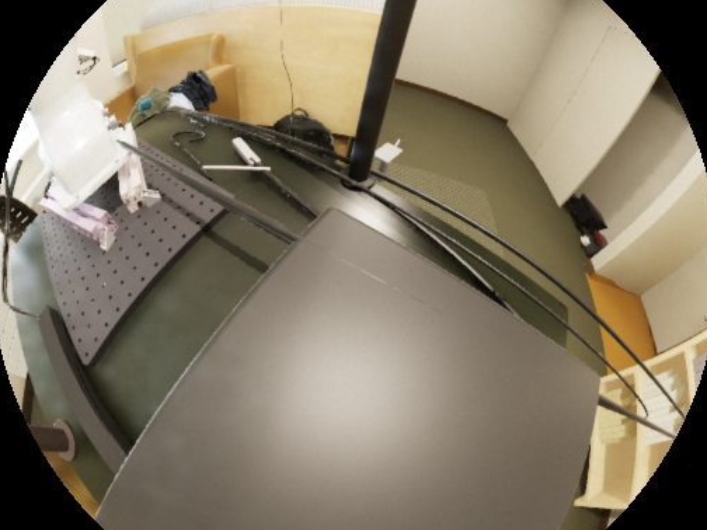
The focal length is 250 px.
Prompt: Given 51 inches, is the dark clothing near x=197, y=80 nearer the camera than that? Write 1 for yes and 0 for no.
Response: 1

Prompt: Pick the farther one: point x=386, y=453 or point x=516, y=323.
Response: point x=516, y=323

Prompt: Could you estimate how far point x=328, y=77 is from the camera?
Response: 40.7 inches

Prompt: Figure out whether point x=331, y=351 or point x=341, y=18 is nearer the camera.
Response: point x=331, y=351

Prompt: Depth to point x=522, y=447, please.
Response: 5.0 inches

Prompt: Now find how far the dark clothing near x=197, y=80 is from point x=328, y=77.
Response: 26.2 inches

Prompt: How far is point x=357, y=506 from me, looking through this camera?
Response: 4.0 inches

